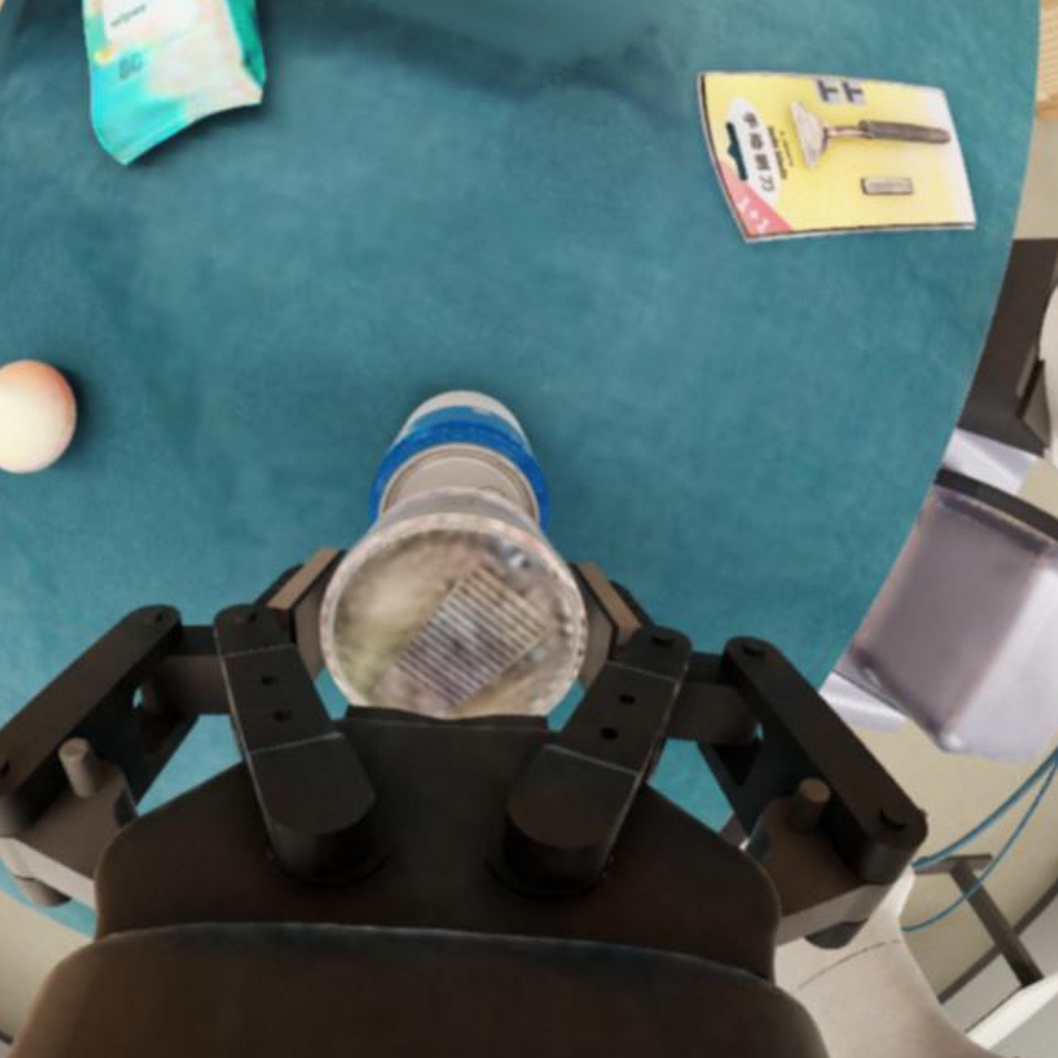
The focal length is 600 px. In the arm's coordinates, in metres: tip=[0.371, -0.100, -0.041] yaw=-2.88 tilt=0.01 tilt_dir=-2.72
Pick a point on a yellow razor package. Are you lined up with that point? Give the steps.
Yellow razor package: pixel (875, 146)
Where the gripper would land: (456, 581)
Error right in the picture: about 0.229 m
Error up in the picture: about 0.211 m
Picture right, in the arm's axes = (cos(yaw), sin(yaw)) = (cos(-2.88), sin(-2.88)) = (-0.966, -0.259)
Picture up, in the arm's axes = (-sin(yaw), cos(yaw)) = (0.259, -0.966)
Move = error right * picture right + error up * picture up = 0.229 * (-0.966, -0.259) + 0.211 * (0.259, -0.966) = (-0.167, -0.263) m
New position = tip + move = (0.371, -0.100) + (-0.167, -0.263) = (0.204, -0.363) m
Distance to move = sqrt((-0.167)^2 + (-0.263)^2) = 0.312 m
Lined up (within 0.02 m)? 0.312 >= 0.02, so no
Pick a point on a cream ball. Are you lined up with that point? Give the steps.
Cream ball: pixel (18, 420)
Where the gripper would land: (456, 581)
Error right in the picture: about -0.231 m
Error up in the picture: about 0.025 m
Picture right, in the arm's axes = (cos(yaw), sin(yaw)) = (cos(-2.88), sin(-2.88)) = (-0.966, -0.259)
Picture up, in the arm's axes = (-sin(yaw), cos(yaw)) = (0.259, -0.966)
Move = error right * picture right + error up * picture up = -0.231 * (-0.966, -0.259) + 0.025 * (0.259, -0.966) = (0.230, 0.036) m
New position = tip + move = (0.371, -0.100) + (0.230, 0.036) = (0.601, -0.064) m
Distance to move = sqrt(0.230^2 + 0.036^2) = 0.233 m
Lined up (within 0.02 m)? 0.233 >= 0.02, so no
